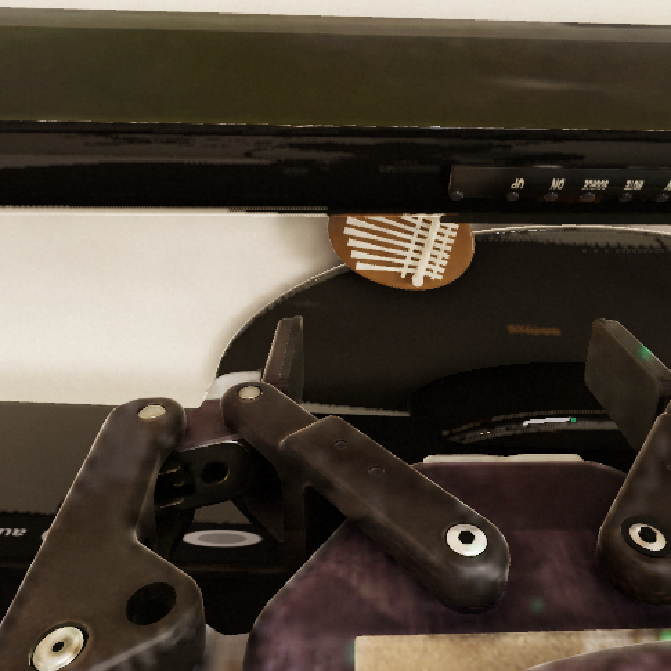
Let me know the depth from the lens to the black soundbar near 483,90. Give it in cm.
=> From where the picture was taken, the black soundbar near 483,90 is about 17cm away.
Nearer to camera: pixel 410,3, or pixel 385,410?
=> Looking at pixel 410,3 and pixel 385,410, what sits nearer the lens is pixel 410,3.
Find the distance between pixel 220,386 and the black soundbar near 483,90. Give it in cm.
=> The 3D distance between pixel 220,386 and the black soundbar near 483,90 comes to 12cm.
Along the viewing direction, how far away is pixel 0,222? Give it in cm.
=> In this image, the depth of pixel 0,222 is roughly 28cm.
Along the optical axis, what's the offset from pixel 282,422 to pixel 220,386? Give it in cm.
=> Behind pixel 282,422, at a greater camera distance, sits pixel 220,386, by 2cm.
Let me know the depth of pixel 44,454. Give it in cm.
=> The image puts pixel 44,454 at a depth of 25cm.
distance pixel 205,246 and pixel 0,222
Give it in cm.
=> The distance of pixel 205,246 from pixel 0,222 is about 10cm.
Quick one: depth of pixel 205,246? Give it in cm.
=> The z-distance from the camera to pixel 205,246 is 28cm.
